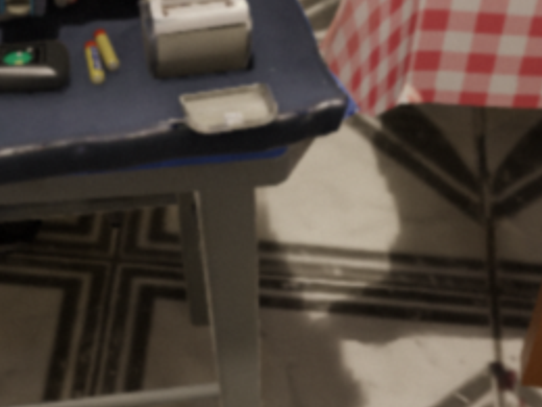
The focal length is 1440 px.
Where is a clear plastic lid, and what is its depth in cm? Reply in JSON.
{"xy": [219, 111], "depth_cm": 100.4}
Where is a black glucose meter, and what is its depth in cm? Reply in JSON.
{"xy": [46, 67], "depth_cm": 101.6}
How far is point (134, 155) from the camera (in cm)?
100.7
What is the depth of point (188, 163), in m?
1.073
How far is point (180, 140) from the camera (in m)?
1.009
